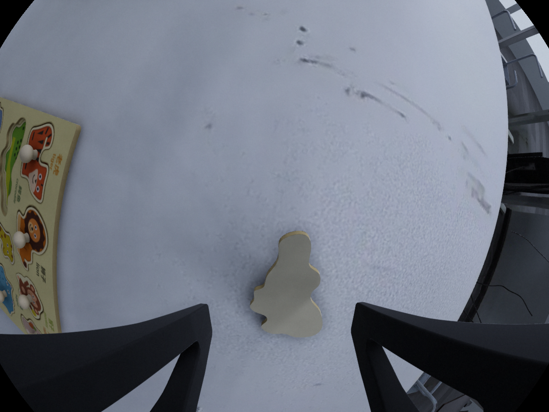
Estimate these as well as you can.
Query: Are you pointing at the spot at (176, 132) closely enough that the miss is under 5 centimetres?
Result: no
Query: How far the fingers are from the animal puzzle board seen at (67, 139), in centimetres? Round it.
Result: approx. 16 centimetres
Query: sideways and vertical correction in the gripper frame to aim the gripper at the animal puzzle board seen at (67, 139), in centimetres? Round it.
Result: left 13 centimetres; up 8 centimetres
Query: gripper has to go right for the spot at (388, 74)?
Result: yes
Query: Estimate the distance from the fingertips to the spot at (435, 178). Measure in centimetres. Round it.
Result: approx. 14 centimetres
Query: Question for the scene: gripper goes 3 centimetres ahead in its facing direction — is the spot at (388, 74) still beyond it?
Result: yes
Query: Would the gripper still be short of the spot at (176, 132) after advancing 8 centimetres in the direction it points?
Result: no
